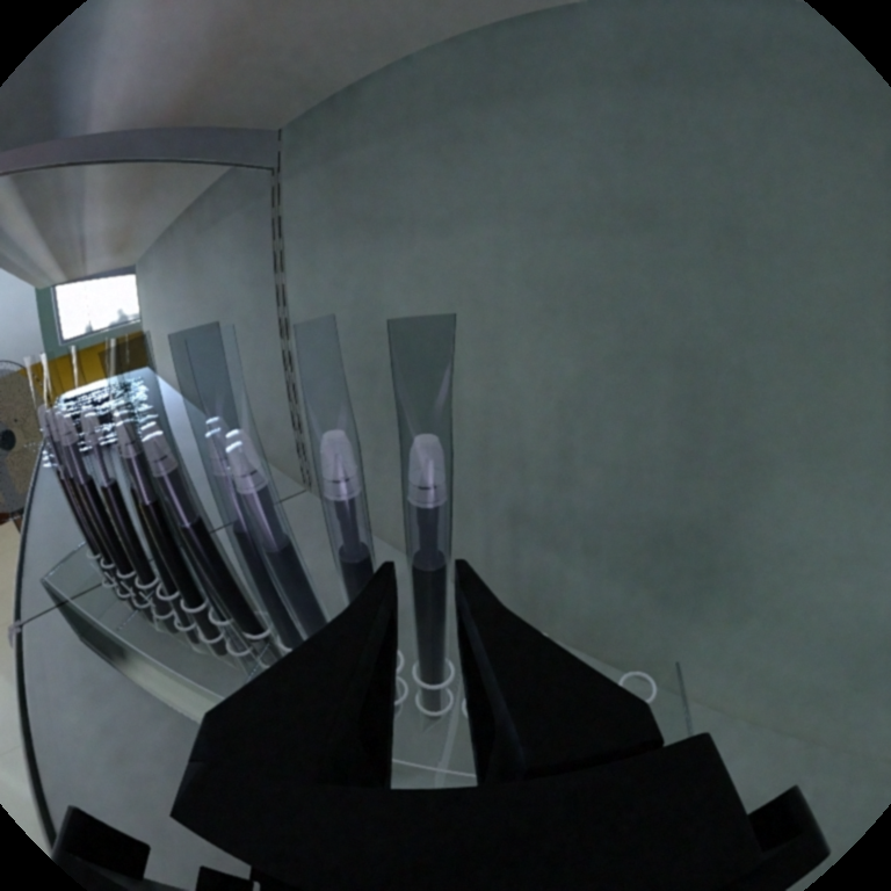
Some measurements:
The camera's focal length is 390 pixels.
How big is the gap between the gripper tips and the spot at [625, 378]? about 0.092 meters
The spot at [498, 15] — how much sideways and how much up or down to line up? 0.029 meters to the right and 0.198 meters up
How far to go forward till I'm level with the spot at [498, 15]? about 0.055 meters
How far should the end effector advance along its axis to be level with the spot at [656, 572]? about 0.012 meters
How far do I shift left or right to line up with the spot at [656, 572]? 0.092 meters to the right
Self-check: in my camera frame, up or down to aim at the spot at [656, 572]? down
